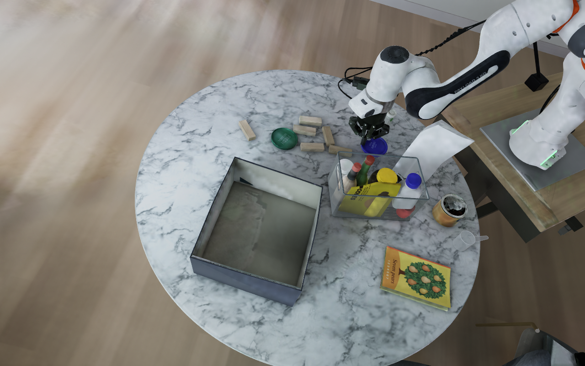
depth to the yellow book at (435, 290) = 112.9 cm.
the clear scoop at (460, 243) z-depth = 120.9 cm.
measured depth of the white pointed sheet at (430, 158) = 126.0 cm.
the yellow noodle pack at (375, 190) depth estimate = 111.7 cm.
